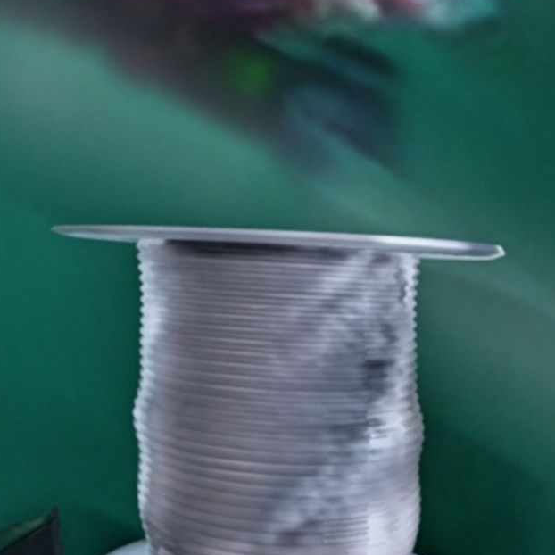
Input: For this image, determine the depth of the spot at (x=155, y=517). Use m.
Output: 0.107 m
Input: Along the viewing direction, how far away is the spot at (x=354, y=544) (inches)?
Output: 3.9 in
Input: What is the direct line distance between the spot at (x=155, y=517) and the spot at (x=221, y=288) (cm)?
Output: 3.5 cm
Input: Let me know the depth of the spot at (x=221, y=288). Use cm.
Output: 9.8 cm
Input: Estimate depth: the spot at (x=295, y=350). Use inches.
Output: 3.8 in
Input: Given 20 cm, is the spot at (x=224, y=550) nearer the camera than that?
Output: yes
